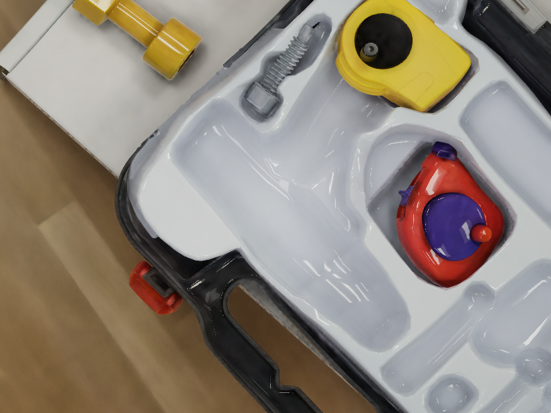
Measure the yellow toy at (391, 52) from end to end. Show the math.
True size ~ 6.5 cm
Opposite edges: (347, 19), (446, 94)
Size in the image = sqrt((446 - 347)**2 + (94 - 19)**2) = 124 px
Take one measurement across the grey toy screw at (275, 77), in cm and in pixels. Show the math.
True size ~ 5.2 cm
Opposite edges: (255, 108), (310, 26)
Size in the image = sqrt((310 - 255)**2 + (108 - 26)**2) = 99 px
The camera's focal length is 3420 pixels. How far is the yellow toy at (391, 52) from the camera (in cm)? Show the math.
Depth = focal length * true size / size in the image = 3420 * 6.5 / 124 = 179.3 cm
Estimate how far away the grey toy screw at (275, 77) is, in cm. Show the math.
Depth = focal length * true size / size in the image = 3420 * 5.2 / 99 = 179.6 cm
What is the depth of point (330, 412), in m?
1.943
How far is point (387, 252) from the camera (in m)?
1.786
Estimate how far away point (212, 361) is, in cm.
194.6
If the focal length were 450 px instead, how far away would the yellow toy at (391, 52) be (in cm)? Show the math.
Depth = focal length * true size / size in the image = 450 * 6.5 / 124 = 23.6 cm
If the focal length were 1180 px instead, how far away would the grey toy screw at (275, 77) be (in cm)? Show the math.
Depth = focal length * true size / size in the image = 1180 * 5.2 / 99 = 62.0 cm
